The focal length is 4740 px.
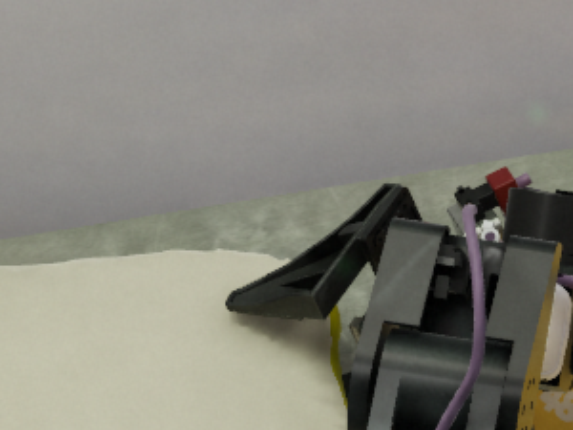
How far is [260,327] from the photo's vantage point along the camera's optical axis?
2877 mm

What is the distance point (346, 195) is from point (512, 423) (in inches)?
26.38

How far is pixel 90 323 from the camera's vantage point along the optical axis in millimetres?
2843

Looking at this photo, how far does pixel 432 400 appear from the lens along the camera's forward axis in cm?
246.3

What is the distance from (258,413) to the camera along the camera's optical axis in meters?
2.789

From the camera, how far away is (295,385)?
2831mm

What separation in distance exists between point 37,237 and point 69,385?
0.990 feet

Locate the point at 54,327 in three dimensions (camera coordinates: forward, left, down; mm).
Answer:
(2836, 139, 67)

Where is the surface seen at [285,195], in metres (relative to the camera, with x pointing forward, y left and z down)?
(3.109, 0.001, -0.013)

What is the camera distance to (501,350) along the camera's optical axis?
247.5 cm

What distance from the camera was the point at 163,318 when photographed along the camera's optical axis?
9.383 ft

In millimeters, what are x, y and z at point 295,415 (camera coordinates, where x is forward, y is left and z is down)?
(2801, -5, 119)

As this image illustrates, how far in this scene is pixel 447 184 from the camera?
3.122 m

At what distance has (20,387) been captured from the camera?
2.777 metres
